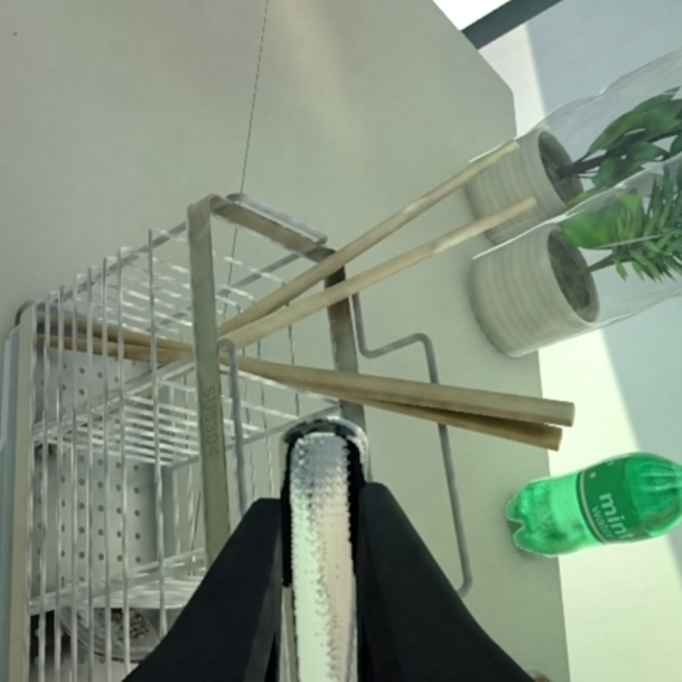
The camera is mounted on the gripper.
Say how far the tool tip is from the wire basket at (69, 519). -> 12.5 inches
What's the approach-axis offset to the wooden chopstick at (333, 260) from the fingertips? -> 10.7 inches
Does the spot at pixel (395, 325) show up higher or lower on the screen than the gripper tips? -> Higher
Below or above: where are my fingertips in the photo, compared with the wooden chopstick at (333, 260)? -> Below
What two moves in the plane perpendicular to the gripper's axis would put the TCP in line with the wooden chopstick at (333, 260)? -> Right 0.2 inches and down 4.2 inches
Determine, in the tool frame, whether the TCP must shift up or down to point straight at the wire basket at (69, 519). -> Down
